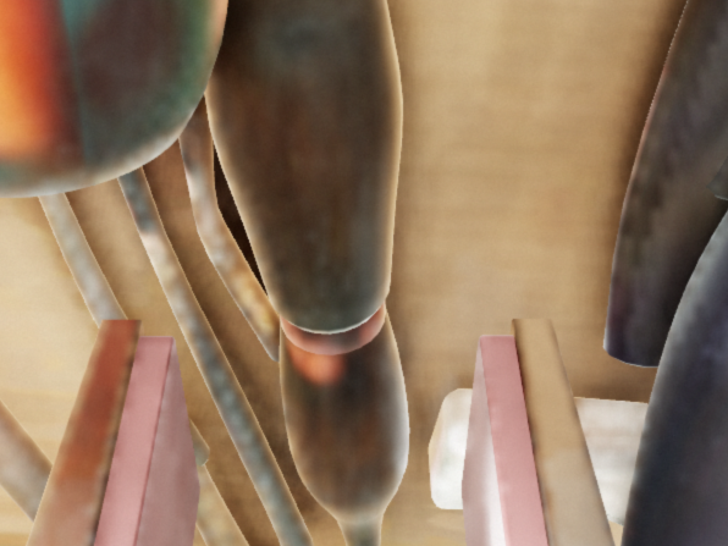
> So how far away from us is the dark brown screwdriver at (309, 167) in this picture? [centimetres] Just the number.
9.5
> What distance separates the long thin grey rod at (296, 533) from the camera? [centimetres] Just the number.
16.1
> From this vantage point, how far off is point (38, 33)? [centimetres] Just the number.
6.6
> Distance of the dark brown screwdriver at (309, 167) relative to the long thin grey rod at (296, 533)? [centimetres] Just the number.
8.3
